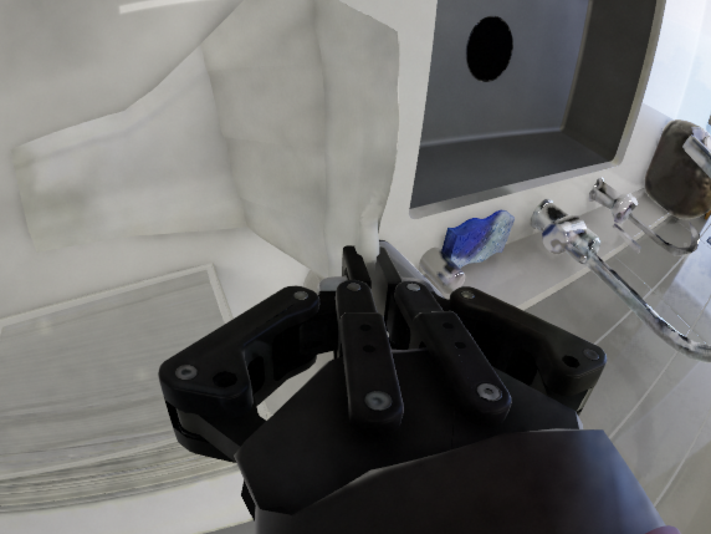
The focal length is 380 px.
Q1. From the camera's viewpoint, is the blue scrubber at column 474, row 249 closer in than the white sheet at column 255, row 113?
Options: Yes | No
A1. No

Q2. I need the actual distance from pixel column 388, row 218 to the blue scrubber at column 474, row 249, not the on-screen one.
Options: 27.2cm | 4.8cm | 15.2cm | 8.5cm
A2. 15.2cm

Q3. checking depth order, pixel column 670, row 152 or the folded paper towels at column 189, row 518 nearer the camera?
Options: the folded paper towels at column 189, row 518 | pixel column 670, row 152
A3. the folded paper towels at column 189, row 518

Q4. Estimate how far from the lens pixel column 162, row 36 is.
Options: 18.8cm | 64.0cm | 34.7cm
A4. 18.8cm

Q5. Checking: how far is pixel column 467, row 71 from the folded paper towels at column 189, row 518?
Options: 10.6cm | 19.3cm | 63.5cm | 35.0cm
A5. 63.5cm

